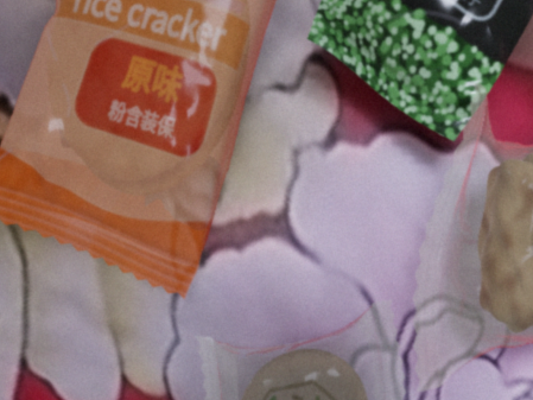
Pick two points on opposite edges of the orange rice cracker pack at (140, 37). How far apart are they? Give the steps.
Actual size ≈ 4.4 cm
Endpoints: (55, 5), (250, 80)
Size in the image = √((250 - 55)² + (80 - 5)²) = 209 px
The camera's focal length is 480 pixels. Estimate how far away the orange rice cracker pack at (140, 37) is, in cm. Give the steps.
Distance from the camera = focal length × actual size / size in the image = 480 × 4.4 / 209 = 10.1 cm
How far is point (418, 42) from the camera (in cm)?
10.9
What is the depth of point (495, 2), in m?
0.11
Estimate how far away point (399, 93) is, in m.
0.12
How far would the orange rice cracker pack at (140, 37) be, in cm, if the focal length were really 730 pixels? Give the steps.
Distance from the camera = focal length × actual size / size in the image = 730 × 4.4 / 209 = 15.4 cm
